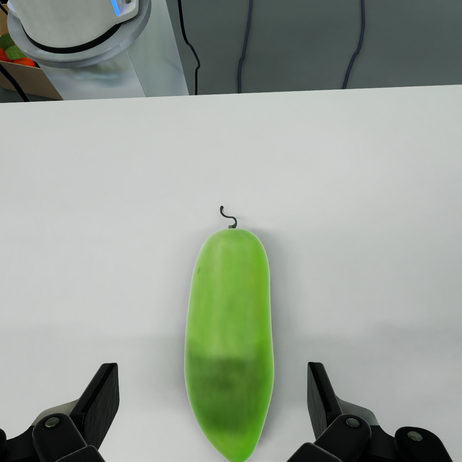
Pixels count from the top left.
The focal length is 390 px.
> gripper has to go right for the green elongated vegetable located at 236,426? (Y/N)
Y
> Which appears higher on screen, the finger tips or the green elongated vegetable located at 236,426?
the finger tips
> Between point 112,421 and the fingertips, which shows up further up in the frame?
the fingertips
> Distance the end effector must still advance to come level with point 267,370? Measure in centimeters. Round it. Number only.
2
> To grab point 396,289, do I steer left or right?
right
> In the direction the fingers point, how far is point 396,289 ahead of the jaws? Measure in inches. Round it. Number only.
3
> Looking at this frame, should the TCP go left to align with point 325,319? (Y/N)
N
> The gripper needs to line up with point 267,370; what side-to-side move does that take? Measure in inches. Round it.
right: 1
